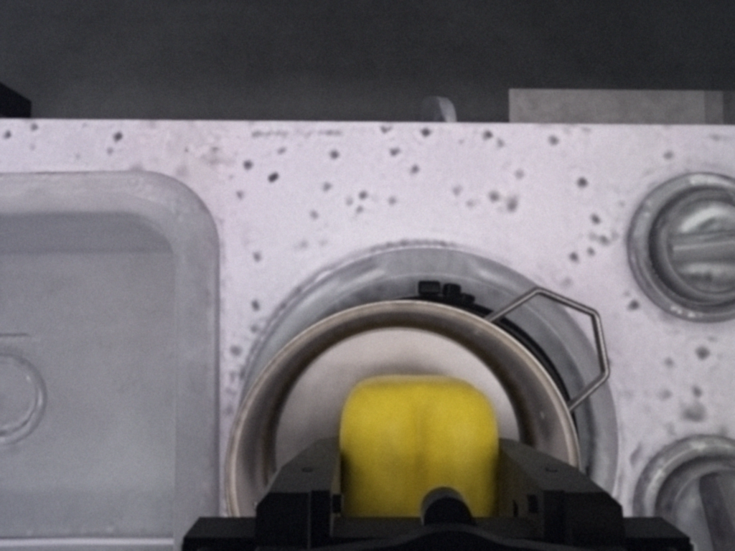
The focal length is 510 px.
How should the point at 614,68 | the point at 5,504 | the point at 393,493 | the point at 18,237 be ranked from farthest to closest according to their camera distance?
the point at 614,68 → the point at 5,504 → the point at 18,237 → the point at 393,493

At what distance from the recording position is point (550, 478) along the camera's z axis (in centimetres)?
10.7

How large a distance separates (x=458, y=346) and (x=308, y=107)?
60.4cm

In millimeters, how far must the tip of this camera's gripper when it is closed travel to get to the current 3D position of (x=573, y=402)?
53

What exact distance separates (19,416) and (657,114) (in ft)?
2.58

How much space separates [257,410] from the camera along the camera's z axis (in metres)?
0.16

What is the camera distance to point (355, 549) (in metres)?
0.08

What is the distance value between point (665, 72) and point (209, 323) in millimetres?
768

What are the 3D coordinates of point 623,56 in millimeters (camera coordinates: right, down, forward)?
(356, -305, 712)

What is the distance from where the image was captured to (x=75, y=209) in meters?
0.19

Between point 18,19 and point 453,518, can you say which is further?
point 18,19

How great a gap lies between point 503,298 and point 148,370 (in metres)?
0.17

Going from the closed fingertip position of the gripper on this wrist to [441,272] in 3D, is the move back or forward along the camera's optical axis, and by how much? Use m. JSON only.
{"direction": "forward", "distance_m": 0.031}

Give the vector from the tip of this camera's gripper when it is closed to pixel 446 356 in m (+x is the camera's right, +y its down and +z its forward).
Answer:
(0.013, -0.032, 0.023)

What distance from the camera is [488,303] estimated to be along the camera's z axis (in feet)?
0.60

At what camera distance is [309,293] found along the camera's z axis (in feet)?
0.60

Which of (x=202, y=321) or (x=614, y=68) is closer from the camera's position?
(x=202, y=321)

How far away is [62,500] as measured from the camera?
246 millimetres

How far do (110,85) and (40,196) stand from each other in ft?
2.04

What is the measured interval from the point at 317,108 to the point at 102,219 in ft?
1.82

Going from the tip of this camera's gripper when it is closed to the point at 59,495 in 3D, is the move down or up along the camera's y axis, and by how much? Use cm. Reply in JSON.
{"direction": "down", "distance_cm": 4.6}

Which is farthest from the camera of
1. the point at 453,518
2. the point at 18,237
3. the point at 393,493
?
the point at 18,237

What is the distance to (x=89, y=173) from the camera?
18.6 centimetres

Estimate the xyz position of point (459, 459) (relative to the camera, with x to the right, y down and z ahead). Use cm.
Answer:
(2.2, 4.5, 12.6)

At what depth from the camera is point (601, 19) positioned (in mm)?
716

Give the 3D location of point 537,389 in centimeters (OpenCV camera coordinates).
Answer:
(5.2, 3.5, 15.6)

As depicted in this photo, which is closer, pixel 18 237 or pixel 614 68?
pixel 18 237
